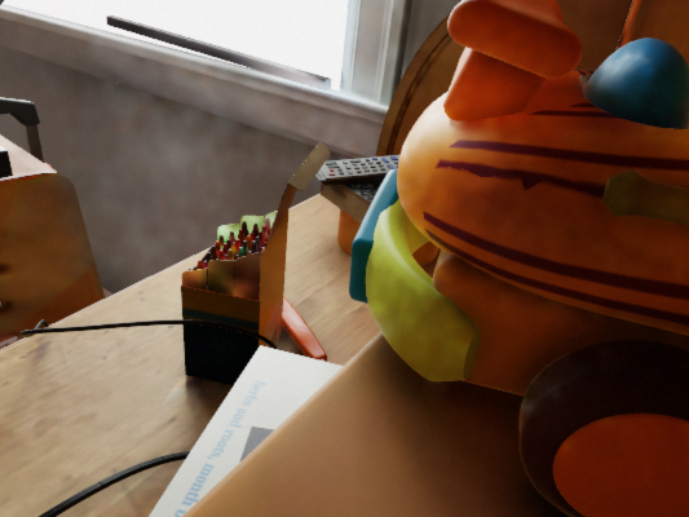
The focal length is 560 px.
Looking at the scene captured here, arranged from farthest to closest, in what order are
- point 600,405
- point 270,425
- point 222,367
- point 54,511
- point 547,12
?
point 222,367
point 54,511
point 270,425
point 547,12
point 600,405

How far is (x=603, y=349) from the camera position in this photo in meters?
0.069

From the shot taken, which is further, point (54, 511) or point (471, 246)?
point (54, 511)

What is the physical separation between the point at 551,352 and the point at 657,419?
2.1 centimetres

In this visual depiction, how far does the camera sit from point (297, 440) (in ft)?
0.273

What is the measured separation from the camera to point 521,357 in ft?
0.277

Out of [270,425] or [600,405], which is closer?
[600,405]

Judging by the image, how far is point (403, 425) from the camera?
0.289 feet

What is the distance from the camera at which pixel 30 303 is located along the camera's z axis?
593 mm

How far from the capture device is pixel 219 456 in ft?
0.513

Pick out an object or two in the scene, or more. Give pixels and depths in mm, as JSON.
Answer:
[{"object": "crayon box", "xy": [255, 296], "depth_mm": 383}, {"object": "black power cable", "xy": [167, 458], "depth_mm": 349}]

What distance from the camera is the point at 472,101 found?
82mm

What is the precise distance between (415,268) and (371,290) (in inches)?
0.43

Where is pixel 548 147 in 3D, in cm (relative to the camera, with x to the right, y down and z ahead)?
(2.7, -1.5, 7.4)

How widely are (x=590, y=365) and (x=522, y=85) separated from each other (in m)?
0.039

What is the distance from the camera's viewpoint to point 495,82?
7.9 cm

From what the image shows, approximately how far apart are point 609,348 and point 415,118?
73.2 centimetres

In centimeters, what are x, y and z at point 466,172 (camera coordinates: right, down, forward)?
(1.7, -1.2, 7.7)
